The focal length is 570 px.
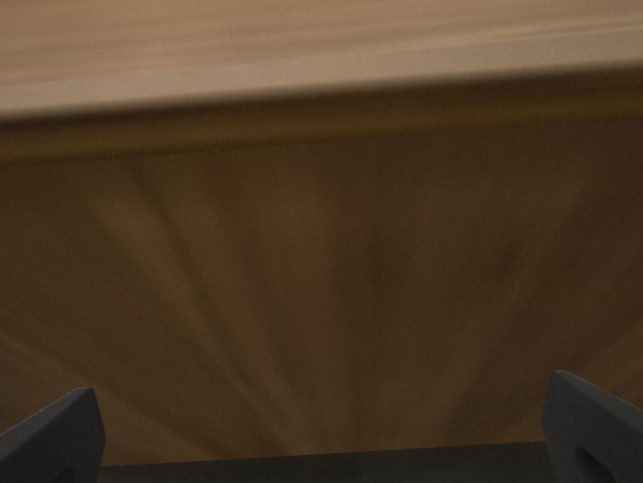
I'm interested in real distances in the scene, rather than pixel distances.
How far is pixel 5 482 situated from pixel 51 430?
0.013m

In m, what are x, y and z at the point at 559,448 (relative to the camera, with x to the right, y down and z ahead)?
(0.046, 0.040, 0.110)

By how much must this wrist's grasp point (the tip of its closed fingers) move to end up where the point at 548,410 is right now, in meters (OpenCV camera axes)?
(0.045, 0.001, -0.001)

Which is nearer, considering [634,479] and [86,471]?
[634,479]

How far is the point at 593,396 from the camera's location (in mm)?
98

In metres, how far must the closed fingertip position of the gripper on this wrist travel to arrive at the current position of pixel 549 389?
0.045

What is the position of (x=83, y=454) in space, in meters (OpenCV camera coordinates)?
(-0.044, 0.040, 0.107)

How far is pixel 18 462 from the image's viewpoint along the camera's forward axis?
0.085 metres

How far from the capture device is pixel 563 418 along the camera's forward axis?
0.108m

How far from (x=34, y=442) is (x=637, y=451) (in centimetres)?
9.1

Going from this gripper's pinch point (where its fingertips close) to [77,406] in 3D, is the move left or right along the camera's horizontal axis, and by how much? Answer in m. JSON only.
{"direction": "left", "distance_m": 0.045}

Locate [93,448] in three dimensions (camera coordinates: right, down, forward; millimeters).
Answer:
(-44, 40, 111)

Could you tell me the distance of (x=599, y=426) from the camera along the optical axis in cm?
9.4

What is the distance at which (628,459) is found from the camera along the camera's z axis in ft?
0.283

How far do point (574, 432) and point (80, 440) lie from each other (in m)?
0.090

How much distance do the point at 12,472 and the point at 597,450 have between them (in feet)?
0.299

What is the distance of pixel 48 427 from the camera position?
9.3 cm

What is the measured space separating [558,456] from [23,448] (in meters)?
0.094

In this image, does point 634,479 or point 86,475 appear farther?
point 86,475

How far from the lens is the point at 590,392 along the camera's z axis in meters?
0.099

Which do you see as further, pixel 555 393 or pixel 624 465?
pixel 555 393

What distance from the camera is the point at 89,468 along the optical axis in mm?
109

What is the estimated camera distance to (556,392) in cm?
11.1
